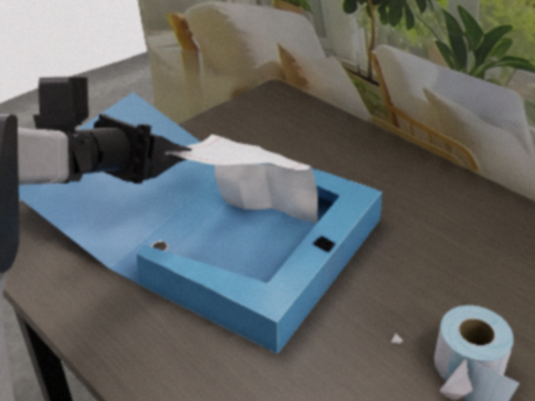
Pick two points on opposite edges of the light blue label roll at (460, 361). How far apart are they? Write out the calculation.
True size ≈ 9.3 cm
Endpoints: (434, 364), (509, 356)
Apparent size = √((509 − 434)² + (364 − 356)²) = 75 px
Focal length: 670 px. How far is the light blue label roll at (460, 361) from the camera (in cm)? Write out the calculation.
Distance from the camera = focal length × true size / apparent size = 670 × 9.3 / 75 = 83.1 cm
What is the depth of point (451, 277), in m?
0.980
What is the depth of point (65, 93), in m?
0.783
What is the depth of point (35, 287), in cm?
96.2
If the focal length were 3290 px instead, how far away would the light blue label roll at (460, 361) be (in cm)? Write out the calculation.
Distance from the camera = focal length × true size / apparent size = 3290 × 9.3 / 75 = 408.0 cm
